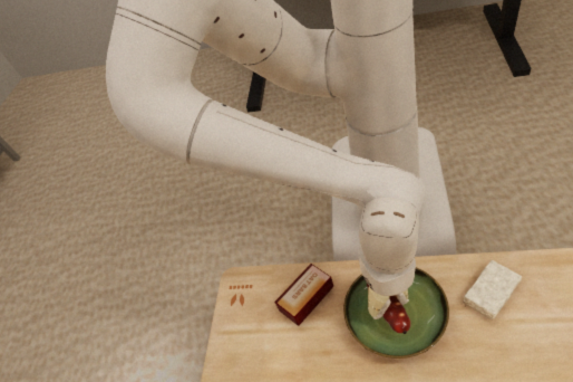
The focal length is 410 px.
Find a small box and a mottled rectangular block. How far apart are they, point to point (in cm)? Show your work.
Small box: pixel (308, 295), depth ≈ 85.3 cm
Mottled rectangular block: pixel (484, 302), depth ≈ 79.2 cm
Gap across the image ≈ 34.1 cm
Depth gap = 85.3 - 79.2 = 6.1 cm
Distance = √(gap across the image² + depth gap²) = √(34.1² + 6.1²) = 34.6 cm
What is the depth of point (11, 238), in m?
1.863
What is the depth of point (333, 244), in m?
1.212
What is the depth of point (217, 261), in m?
1.574
